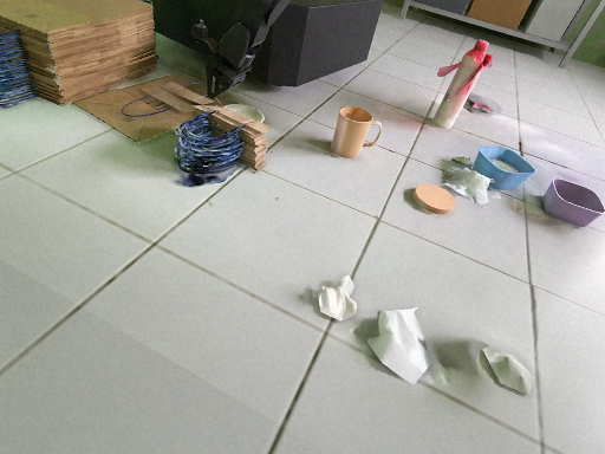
If you measured from the camera, how much farther would the orange round lid at [443, 201] be than the large paper scrap at [394, 348]? Reply in plain English. The orange round lid at [443, 201] sits deeper in the scene than the large paper scrap at [394, 348], by 29.8 cm.
Say which is nearer to the lens: the spot at pixel [202, 15] or the brown paper bag at [151, 123]. Reply in plain English. When the spot at pixel [202, 15] and the brown paper bag at [151, 123] are compared by distance to the camera, the closer is the brown paper bag at [151, 123].
What's the straight distance from the white tube at [469, 72] over to the large paper scrap at [394, 348]? Reply in plain English. A string stretched from the white tube at [469, 72] to the large paper scrap at [394, 348] would measure 87.2 cm.
From the camera's viewpoint, is the spot at pixel [455, 45] closer in than the white tube at [469, 72]? no
How far from the brown paper bag at [151, 123] is the orange round lid at [443, 201]? Reply in plain English. A straight line from the orange round lid at [443, 201] to the brown paper bag at [151, 123] would be 69.4 cm long.
Work out how far the spot at pixel [396, 27] is from the camera's viewpoint. Reply in plain English. The image puts the spot at pixel [396, 27] at a depth of 210.1 cm.
